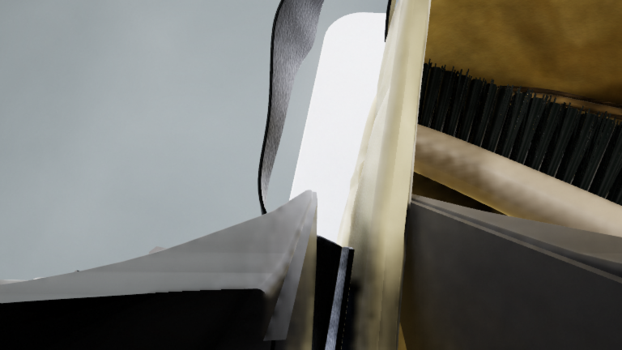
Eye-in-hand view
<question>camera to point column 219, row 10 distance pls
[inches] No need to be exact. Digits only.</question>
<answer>57</answer>
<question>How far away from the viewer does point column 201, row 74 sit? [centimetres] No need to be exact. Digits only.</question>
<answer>133</answer>
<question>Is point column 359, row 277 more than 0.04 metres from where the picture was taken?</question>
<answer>Yes</answer>
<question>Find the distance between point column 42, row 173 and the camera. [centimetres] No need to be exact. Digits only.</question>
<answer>123</answer>
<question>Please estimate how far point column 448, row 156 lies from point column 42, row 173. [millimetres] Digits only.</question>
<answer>1443</answer>
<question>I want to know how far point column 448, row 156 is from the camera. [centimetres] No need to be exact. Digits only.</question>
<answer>18</answer>
